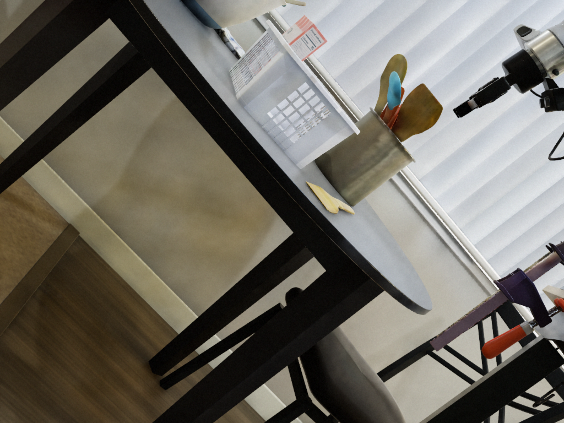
Now determine: the light blue utensil at (394, 79) or point (223, 285), which is farther from the camera?
Point (223, 285)
Is the white basket at (283, 86) less than 0.5 m from the camera? Write 1 for yes and 0 for no.
0
How long would a straight line from the light blue utensil at (394, 79) to the white basket at (283, 86) be? (Unit: m)
Roughly 0.31 m
What's the depth of the wooden spatula at (414, 106) in this frame? (Unit: m)
Roughly 1.32 m
